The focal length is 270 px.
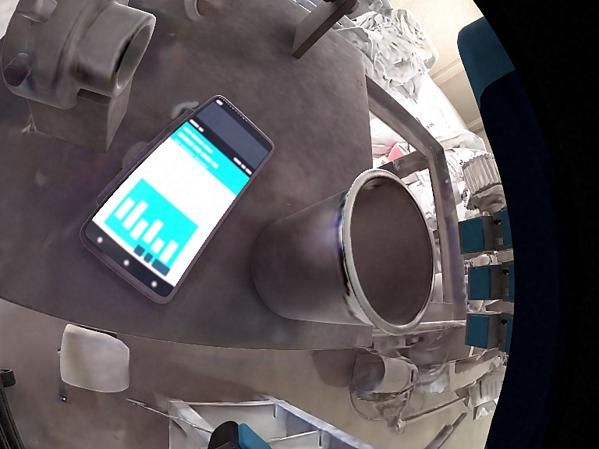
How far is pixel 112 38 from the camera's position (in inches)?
3.28

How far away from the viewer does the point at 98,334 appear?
0.539 m

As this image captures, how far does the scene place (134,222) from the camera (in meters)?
0.151

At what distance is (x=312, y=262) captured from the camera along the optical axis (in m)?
0.164

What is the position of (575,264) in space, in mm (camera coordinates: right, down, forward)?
(75, 11, 45)

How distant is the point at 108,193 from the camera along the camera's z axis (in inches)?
5.92

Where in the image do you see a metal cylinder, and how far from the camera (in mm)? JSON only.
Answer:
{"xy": [352, 238], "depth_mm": 259}

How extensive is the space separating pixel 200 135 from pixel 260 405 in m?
0.913

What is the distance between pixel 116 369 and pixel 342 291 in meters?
0.681

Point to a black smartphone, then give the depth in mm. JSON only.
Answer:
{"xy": [126, 227], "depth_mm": 147}

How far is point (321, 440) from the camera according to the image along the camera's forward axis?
1.885 ft

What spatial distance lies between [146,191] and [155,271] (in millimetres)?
54

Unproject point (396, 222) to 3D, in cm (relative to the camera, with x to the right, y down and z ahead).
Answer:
(8.3, -0.2, 21.9)

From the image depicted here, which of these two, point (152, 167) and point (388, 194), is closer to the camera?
point (152, 167)

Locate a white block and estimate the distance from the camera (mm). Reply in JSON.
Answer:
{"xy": [79, 350], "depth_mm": 453}

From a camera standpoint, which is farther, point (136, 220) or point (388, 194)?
point (388, 194)

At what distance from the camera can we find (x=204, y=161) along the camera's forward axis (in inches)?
7.54

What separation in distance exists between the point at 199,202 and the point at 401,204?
155 mm

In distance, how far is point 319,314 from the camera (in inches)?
7.12
